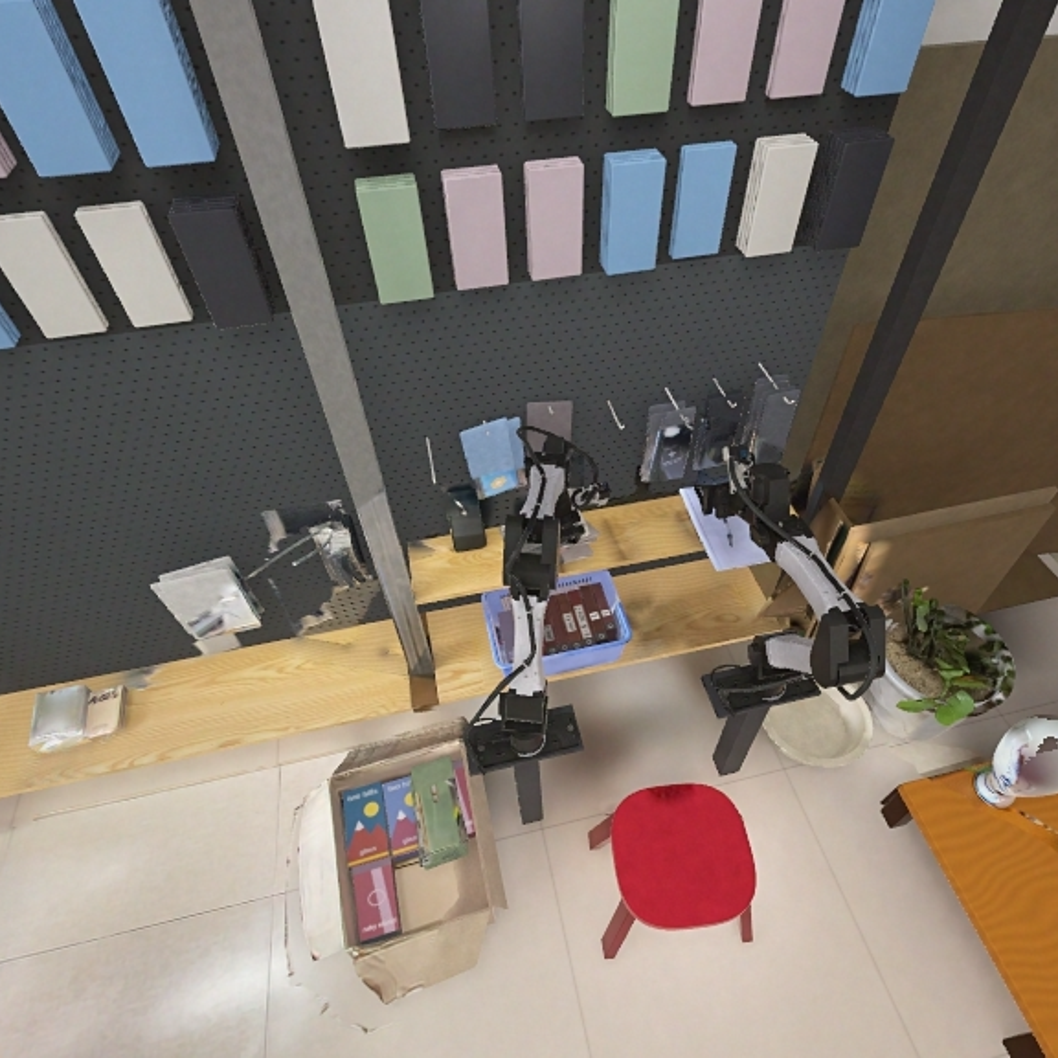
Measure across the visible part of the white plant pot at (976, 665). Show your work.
Real span ~ 36.1 cm
Edges: (905, 739), (969, 611)
Apparent span = sqrt((969 - 905)**2 + (739 - 611)**2) = 143 px
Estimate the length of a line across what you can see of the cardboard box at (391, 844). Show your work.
Real span ~ 53.1 cm
Edges: (371, 743), (420, 989)
Apparent span = sqrt((420 - 371)**2 + (989 - 743)**2) = 251 px
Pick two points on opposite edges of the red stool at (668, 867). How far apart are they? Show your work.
Real span ~ 26.8 cm
Edges: (615, 874), (752, 858)
Apparent span = sqrt((752 - 615)**2 + (874 - 858)**2) = 138 px
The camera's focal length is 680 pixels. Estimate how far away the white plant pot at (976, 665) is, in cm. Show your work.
Distance = focal length * real span / apparent span = 680 * 36.1 / 143 = 171.7 cm
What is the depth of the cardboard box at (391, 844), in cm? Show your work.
Distance = focal length * real span / apparent span = 680 * 53.1 / 251 = 143.9 cm
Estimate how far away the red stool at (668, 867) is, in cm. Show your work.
Distance = focal length * real span / apparent span = 680 * 26.8 / 138 = 132.1 cm
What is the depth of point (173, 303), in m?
1.055
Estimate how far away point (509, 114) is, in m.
0.993
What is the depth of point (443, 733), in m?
1.677
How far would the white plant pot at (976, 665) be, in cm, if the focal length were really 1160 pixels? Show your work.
Distance = focal length * real span / apparent span = 1160 * 36.1 / 143 = 292.8 cm
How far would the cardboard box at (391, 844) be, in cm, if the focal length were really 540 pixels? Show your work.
Distance = focal length * real span / apparent span = 540 * 53.1 / 251 = 114.2 cm
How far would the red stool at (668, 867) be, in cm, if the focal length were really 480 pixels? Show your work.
Distance = focal length * real span / apparent span = 480 * 26.8 / 138 = 93.2 cm
